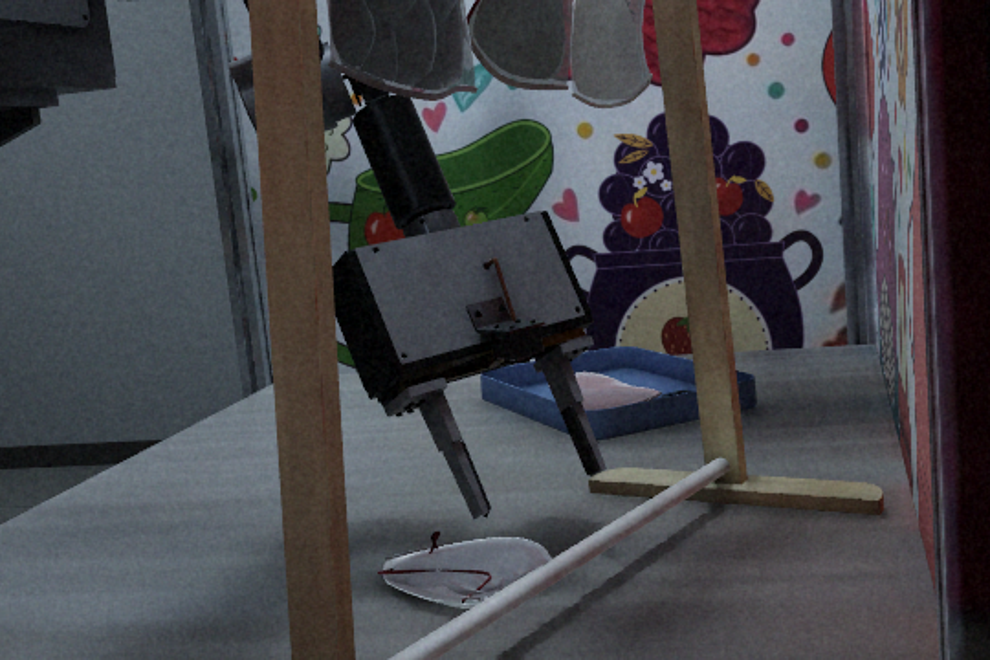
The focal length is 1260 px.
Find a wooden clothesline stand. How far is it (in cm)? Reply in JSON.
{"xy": [288, 109], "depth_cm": 52.0}
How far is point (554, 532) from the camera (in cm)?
87.0
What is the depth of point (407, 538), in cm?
88.9
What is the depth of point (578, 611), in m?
0.724
